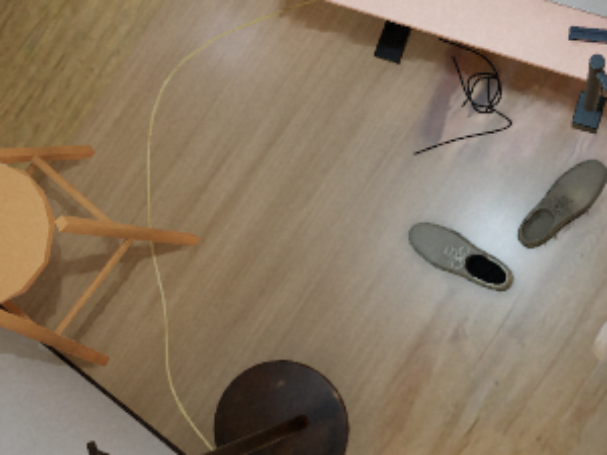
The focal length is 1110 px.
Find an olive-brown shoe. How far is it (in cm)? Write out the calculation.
Location: (583, 191)
Endpoints: (522, 244), (602, 163)
Size in pixels = sqrt((602 - 522)^2 + (244 - 163)^2) = 114 px
Physical size: about 31.0 cm
Depth = focal length * physical size / size in pixels = 1110 * 31.0 / 114 = 301.8 cm
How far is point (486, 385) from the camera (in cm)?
293.3
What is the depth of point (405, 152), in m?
3.096
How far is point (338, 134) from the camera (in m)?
3.146
